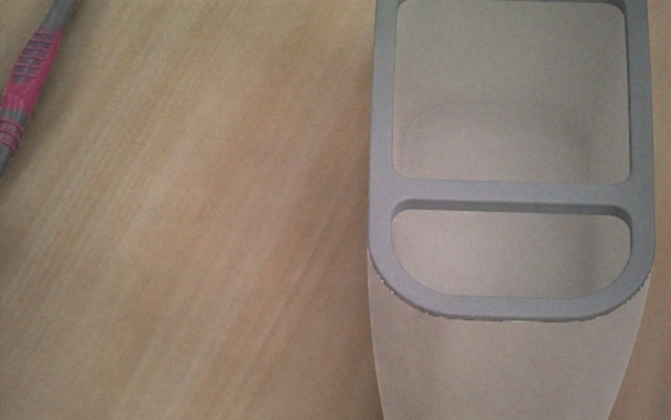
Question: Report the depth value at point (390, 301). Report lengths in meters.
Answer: 0.613

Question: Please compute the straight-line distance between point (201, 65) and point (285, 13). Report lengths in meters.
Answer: 0.037

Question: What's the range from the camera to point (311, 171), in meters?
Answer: 0.762

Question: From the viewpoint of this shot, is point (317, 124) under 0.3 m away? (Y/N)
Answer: N.

